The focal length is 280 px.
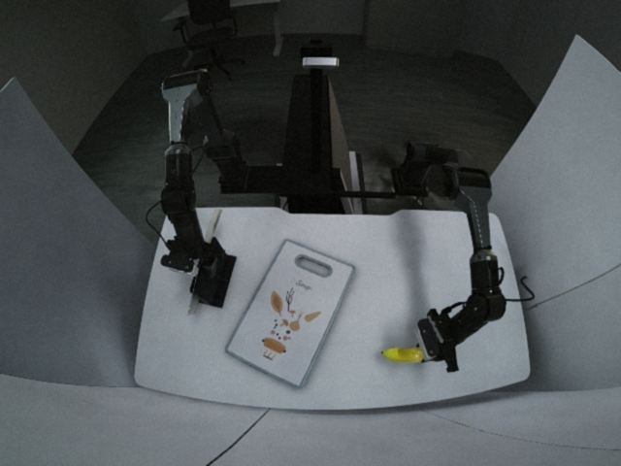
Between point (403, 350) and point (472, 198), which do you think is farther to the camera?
point (403, 350)

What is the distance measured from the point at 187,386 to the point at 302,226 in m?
0.574

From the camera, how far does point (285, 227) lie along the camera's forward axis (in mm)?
842

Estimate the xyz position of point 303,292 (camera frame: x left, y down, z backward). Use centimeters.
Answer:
(1.9, 16.0, -73.2)

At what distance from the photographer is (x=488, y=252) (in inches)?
17.25

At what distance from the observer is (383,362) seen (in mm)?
647

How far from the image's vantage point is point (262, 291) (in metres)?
0.735

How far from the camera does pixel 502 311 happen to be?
41.1 centimetres

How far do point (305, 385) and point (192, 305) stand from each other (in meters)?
0.343

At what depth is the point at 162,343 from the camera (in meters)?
0.668

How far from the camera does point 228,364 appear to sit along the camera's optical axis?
2.127ft

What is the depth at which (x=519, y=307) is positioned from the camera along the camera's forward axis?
2.274 ft

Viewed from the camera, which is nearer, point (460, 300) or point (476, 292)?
point (476, 292)

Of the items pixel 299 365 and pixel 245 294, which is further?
pixel 245 294

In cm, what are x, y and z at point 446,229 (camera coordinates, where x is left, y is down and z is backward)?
(-44.5, -1.1, -83.2)

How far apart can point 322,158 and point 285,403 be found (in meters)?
0.795

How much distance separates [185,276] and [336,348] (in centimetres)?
47.9
